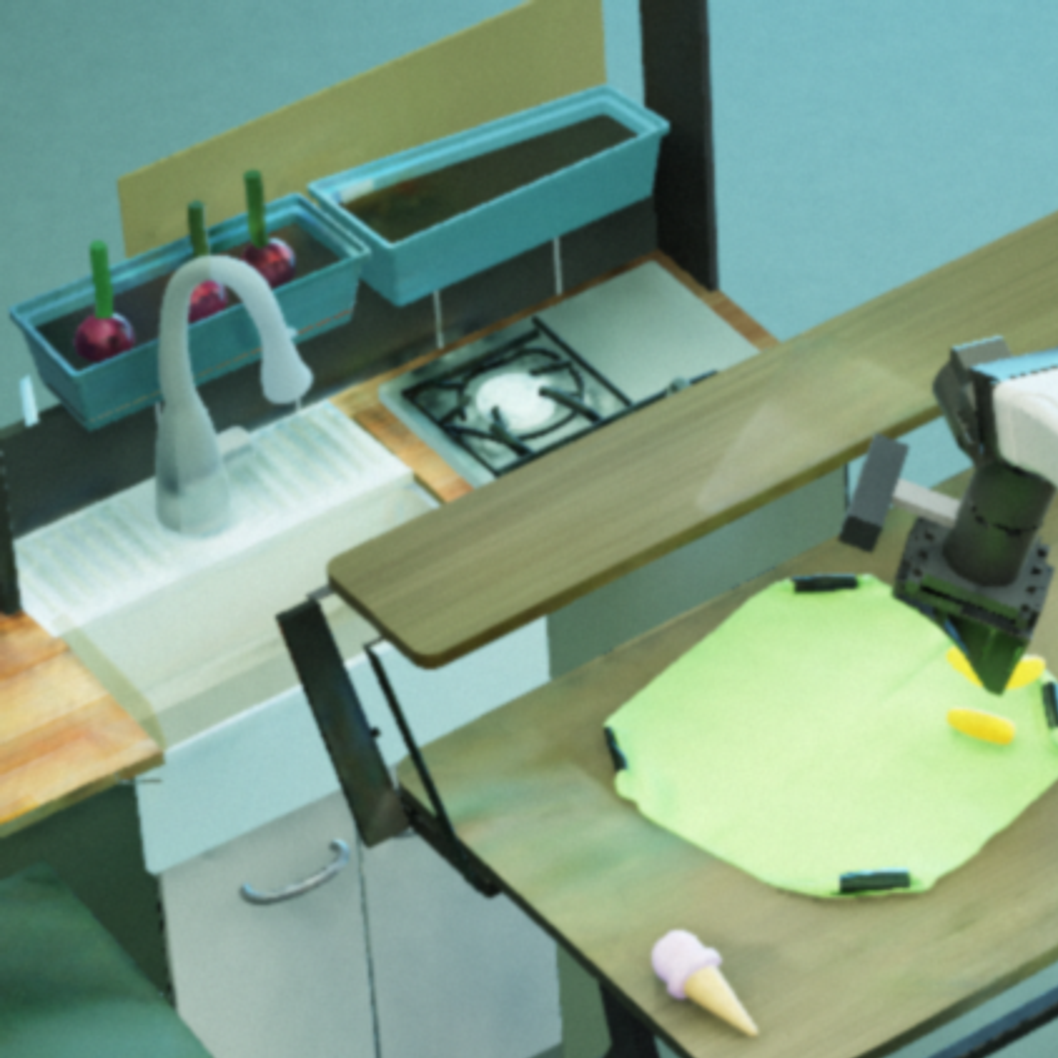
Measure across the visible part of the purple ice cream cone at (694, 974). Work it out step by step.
Real size ≈ 9.0 cm
Opposite edges: (660, 940), (755, 1035)
Size in pixels = √((755 - 660)² + (1035 - 940)²) = 134 px
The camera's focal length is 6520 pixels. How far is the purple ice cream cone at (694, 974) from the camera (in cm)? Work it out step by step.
Distance from the camera = focal length × real size / size in pixels = 6520 × 9.0 / 134 = 437.9 cm
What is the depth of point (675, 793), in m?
4.49
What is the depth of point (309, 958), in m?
5.02
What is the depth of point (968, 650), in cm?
446.3
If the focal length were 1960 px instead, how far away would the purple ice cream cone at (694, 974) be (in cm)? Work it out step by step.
Distance from the camera = focal length × real size / size in pixels = 1960 × 9.0 / 134 = 131.6 cm
